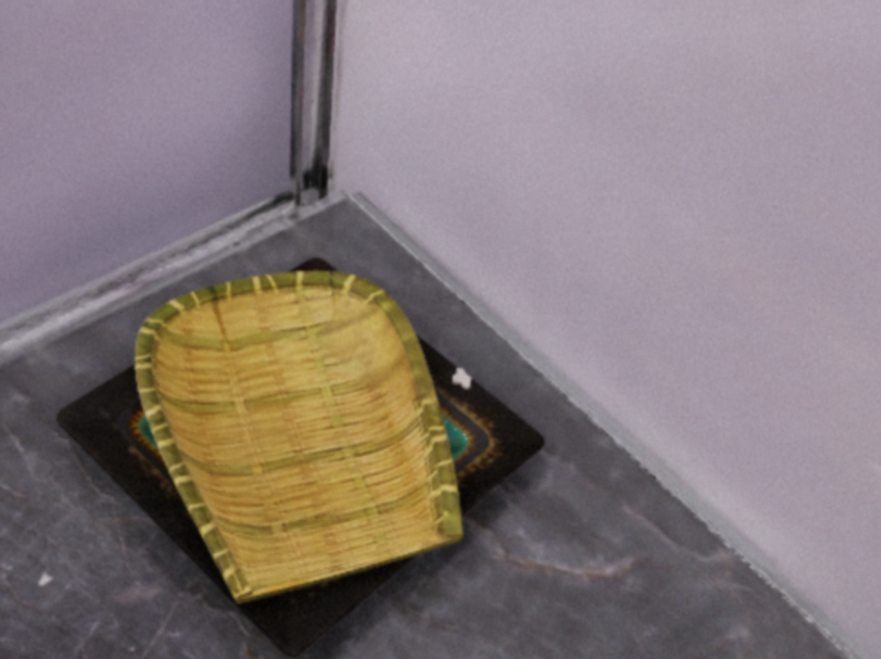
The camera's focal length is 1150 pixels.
Operator: Determine the physical width of the woven tray. [mm] Answer in JSON.
Robot: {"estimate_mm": 162}
Operator: How far does the camera sit from the woven tray? [mm] Answer in JSON.
Robot: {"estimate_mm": 665}
